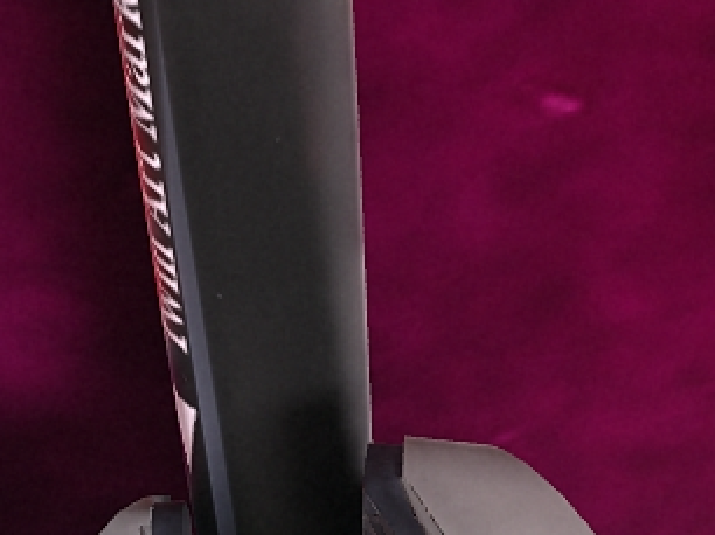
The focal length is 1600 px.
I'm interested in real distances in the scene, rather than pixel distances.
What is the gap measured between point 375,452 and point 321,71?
2.5 centimetres

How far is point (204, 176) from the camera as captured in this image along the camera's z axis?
0.10 meters

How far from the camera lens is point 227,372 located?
0.371ft

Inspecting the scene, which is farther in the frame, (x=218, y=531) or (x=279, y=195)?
(x=218, y=531)

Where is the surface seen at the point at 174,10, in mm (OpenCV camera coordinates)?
(-11, -15, 94)

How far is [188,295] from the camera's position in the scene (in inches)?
4.29

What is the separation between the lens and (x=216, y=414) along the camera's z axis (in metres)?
0.12

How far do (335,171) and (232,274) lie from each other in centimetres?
1.0

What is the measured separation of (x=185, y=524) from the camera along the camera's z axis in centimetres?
12.6

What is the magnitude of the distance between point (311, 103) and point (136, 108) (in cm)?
1.1

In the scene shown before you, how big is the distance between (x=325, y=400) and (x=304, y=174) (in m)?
0.02

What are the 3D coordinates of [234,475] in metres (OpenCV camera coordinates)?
(-0.009, 0.015, 0.120)

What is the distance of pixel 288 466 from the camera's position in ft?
0.39

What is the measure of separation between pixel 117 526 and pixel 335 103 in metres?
0.04

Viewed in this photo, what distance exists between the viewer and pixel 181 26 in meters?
0.10

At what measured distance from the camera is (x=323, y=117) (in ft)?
0.33

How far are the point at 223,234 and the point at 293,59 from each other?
1.4cm

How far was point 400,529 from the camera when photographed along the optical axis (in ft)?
0.32

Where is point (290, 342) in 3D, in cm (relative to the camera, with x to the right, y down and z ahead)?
(-0.5, 0.5, 11.2)
